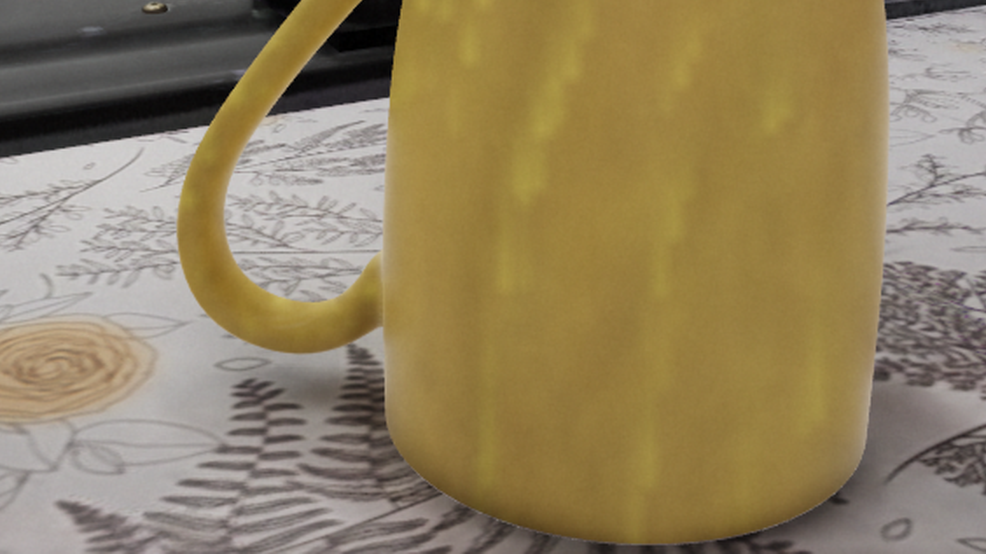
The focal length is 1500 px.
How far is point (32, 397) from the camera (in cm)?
26.2
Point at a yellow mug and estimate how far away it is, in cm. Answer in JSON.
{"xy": [640, 51], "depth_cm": 19.7}
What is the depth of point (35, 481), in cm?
23.7
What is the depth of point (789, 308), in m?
0.211
